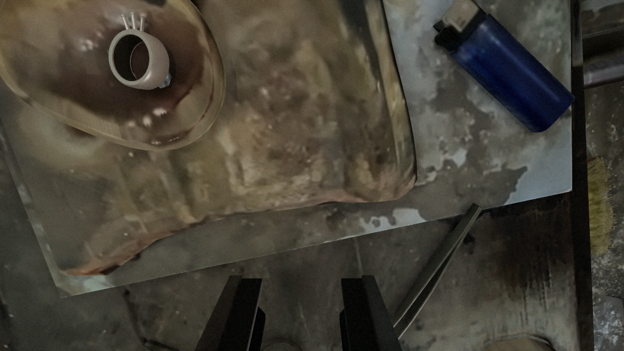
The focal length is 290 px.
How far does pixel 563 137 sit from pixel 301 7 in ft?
0.521

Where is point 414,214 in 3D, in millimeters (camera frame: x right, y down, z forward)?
(60, 23, 170)

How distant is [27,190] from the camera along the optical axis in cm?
16.6

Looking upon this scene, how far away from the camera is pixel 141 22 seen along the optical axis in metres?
0.119

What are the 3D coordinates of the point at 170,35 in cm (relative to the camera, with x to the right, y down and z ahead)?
(-6.0, -5.9, 12.3)

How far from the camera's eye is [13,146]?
0.144 metres

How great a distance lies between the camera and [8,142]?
16.1 cm

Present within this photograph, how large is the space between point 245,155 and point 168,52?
5.5 cm

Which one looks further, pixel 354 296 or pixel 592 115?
pixel 592 115

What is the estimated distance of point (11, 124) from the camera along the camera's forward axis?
0.463 ft

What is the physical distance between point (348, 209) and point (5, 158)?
0.195m

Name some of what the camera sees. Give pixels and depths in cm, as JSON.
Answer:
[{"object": "blue lighter", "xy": [540, 108], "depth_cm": 14.8}, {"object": "small ring", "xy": [122, 39], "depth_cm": 11.8}, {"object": "brush", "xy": [601, 223], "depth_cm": 28.1}, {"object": "metal tweezers", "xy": [441, 263], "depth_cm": 17.0}]

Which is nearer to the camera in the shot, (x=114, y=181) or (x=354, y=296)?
(x=354, y=296)

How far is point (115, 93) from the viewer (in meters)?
0.127

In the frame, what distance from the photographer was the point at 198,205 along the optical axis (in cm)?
15.0

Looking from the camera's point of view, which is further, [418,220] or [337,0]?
[418,220]

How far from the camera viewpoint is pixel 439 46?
0.501 ft

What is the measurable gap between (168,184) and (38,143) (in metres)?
0.067
